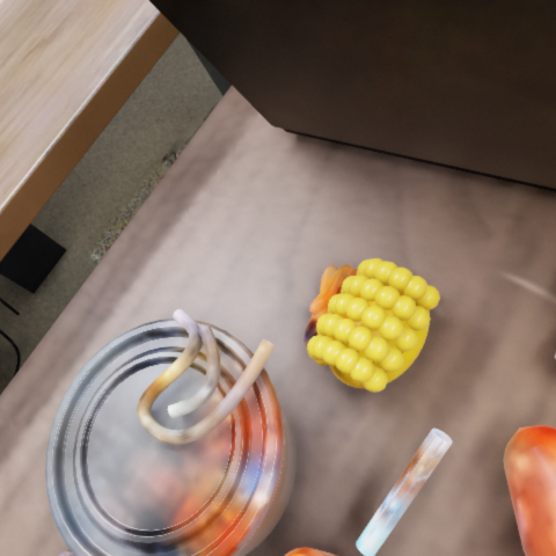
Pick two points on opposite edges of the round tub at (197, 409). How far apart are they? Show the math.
Physical span ~ 13.2 cm
Endpoints: (50, 432), (293, 432)
Apparent span = 293 - 50 = 243 px
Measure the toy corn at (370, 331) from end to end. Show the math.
Physical span ~ 6.6 cm
Endpoints: (341, 382), (407, 270)
Apparent span = sqrt((407 - 341)**2 + (382 - 270)**2) = 130 px
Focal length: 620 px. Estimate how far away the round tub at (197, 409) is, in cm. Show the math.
Depth = focal length * physical span / apparent span = 620 * 13.2 / 243 = 33.7 cm
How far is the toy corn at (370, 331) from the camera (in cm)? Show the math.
Depth = focal length * physical span / apparent span = 620 * 6.6 / 130 = 31.5 cm
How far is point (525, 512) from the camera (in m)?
0.246
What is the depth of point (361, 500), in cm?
31.7
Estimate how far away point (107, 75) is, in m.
0.407
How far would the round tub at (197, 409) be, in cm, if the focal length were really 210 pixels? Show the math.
Depth = focal length * physical span / apparent span = 210 * 13.2 / 243 = 11.4 cm
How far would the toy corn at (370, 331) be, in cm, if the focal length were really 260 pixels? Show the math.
Depth = focal length * physical span / apparent span = 260 * 6.6 / 130 = 13.2 cm
